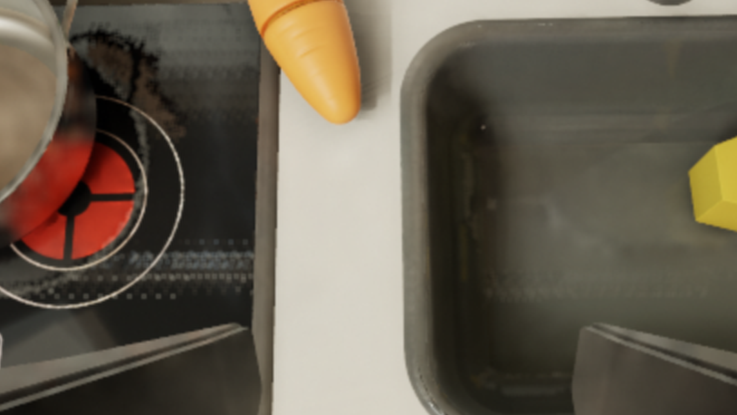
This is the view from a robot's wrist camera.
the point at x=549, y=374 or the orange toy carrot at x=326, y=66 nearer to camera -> The orange toy carrot at x=326, y=66 is nearer.
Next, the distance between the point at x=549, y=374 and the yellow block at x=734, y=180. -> Straight line: 12.1 cm.
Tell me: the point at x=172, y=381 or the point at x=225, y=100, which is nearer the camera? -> The point at x=172, y=381, I think.
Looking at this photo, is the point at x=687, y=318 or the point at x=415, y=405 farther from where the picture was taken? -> It would be the point at x=687, y=318.
